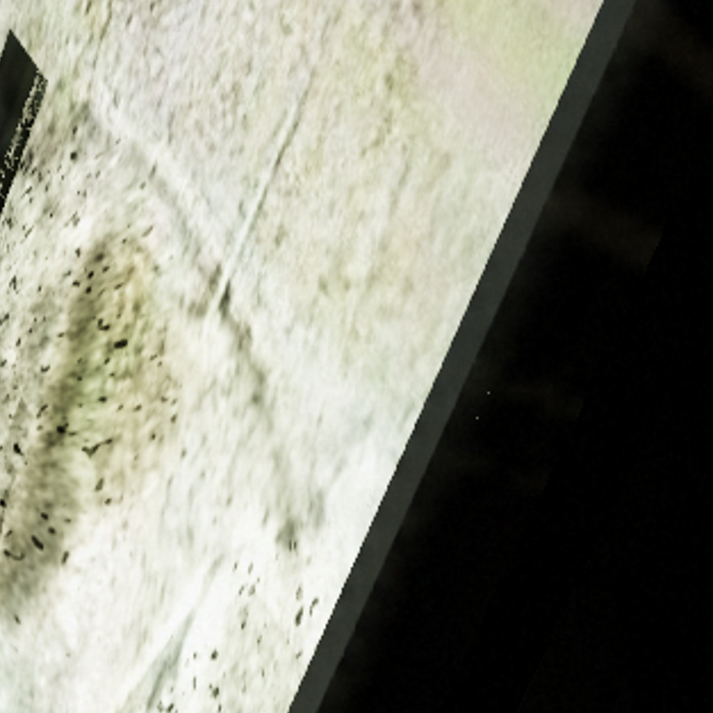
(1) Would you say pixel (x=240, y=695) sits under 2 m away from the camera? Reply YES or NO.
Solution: YES.
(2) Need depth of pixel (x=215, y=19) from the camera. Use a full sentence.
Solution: The distance from the camera to pixel (x=215, y=19) is 1.205 m.
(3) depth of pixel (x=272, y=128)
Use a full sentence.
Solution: The distance from the camera to pixel (x=272, y=128) comes out to 1.144 m.
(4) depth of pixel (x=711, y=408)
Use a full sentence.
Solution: The camera is separated from pixel (x=711, y=408) by 0.907 m.
